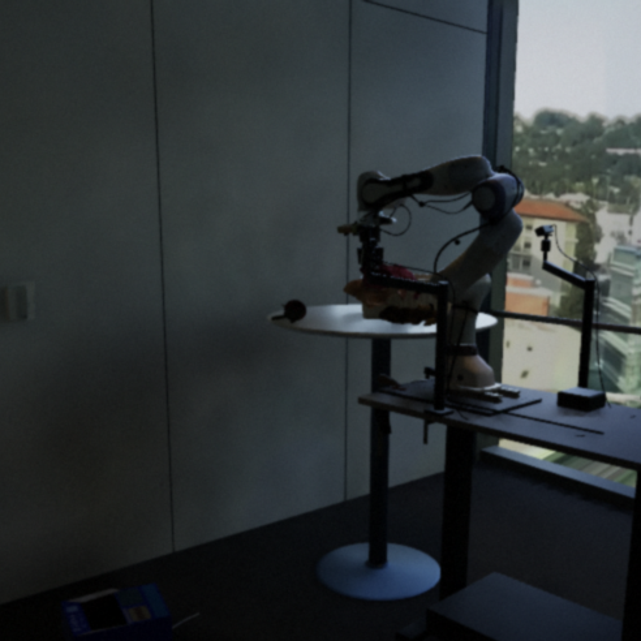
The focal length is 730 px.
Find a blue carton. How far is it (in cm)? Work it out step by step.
Location: (127, 635)
Edges: (64, 637), (170, 612)
Size in the image = sqrt((170 - 64)^2 + (637 - 612)^2) = 109 px
Physical size: about 37.2 cm
Distance = focal length * physical size / size in the image = 730 * 37.2 / 109 = 249.1 cm
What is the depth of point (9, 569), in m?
2.82
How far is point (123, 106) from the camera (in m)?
2.80
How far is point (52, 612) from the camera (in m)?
2.77
